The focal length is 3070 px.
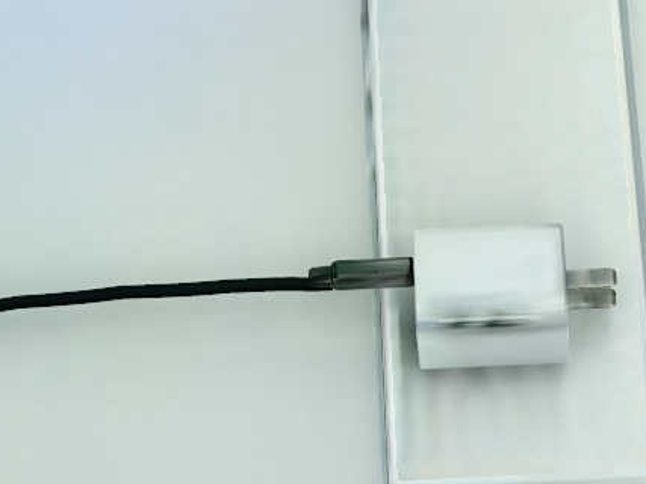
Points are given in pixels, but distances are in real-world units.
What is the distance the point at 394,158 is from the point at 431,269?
0.234 ft

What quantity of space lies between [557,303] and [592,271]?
0.021m

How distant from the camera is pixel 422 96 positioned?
1.003 metres

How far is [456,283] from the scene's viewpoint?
36.54 inches

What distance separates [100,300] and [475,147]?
0.436 feet

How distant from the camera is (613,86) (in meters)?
1.000

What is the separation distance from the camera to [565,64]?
39.58 inches

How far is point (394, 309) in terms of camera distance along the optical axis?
0.964 meters

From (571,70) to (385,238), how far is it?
0.087 metres

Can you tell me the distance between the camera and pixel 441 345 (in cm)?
93.5

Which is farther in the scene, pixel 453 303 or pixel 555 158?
pixel 555 158

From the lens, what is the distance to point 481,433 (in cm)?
94.0

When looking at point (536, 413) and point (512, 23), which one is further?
point (512, 23)

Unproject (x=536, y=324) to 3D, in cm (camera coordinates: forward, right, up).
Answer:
(92.4, 6.4, -2.5)

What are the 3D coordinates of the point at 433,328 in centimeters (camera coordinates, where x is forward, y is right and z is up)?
(92.6, 3.3, -2.6)

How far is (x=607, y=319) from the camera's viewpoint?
95.7 centimetres

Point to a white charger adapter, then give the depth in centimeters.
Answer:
[466, 315], 92.4 centimeters
